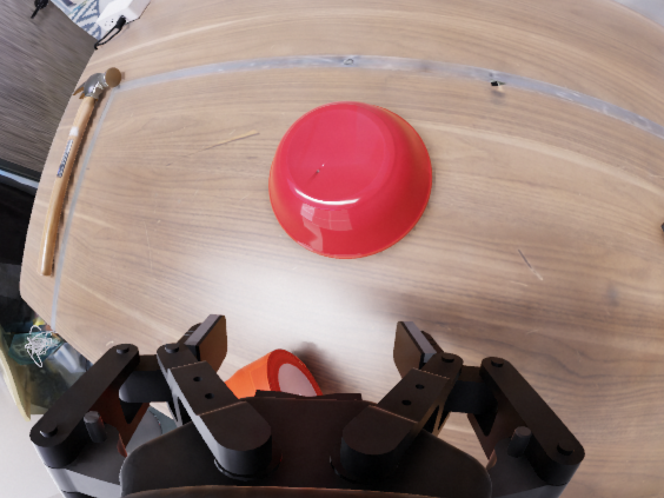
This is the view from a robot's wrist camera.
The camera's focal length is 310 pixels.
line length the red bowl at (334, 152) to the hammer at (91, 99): 52.3 centimetres
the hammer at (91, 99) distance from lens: 41.8 centimetres
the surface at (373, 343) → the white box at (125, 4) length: 79.7 centimetres
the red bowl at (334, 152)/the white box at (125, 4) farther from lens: the white box
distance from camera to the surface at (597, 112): 24.3 centimetres
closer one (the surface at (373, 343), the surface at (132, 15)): the surface at (373, 343)
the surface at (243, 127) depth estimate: 34.0 centimetres
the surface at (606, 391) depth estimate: 20.9 centimetres
